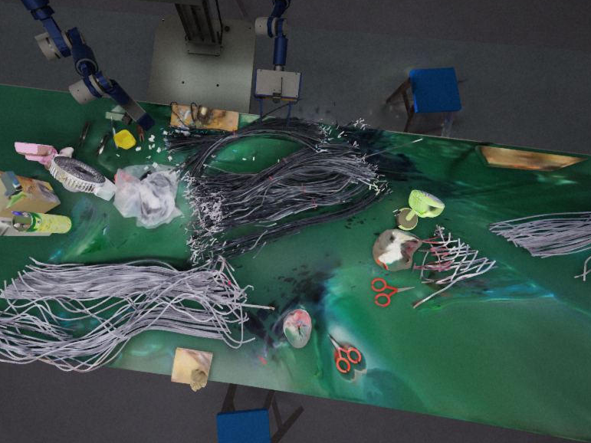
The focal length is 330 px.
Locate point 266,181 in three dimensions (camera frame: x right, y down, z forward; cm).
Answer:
(-10.1, -13.8, 111.6)

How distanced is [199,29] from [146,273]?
3.756ft

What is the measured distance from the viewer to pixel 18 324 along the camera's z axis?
111.5 centimetres

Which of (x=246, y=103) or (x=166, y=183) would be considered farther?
(x=246, y=103)

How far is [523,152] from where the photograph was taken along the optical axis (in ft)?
4.281

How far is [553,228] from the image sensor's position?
126.3 cm

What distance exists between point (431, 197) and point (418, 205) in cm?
9.2

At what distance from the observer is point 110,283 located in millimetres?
1137

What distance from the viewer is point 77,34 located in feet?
3.073

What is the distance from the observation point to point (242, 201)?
3.505 feet

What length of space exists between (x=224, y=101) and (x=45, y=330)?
1.242 metres

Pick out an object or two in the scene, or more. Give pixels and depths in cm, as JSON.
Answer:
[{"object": "clear plastic bag", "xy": [150, 191], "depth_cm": 115.8}]

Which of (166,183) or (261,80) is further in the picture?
(166,183)

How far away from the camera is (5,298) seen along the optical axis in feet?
3.592

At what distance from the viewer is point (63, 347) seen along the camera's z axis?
1.114 m

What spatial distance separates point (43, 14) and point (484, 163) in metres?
1.544

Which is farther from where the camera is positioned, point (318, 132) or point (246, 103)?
point (246, 103)

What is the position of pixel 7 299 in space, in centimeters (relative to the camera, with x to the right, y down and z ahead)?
(-100.8, 27.2, 108.7)
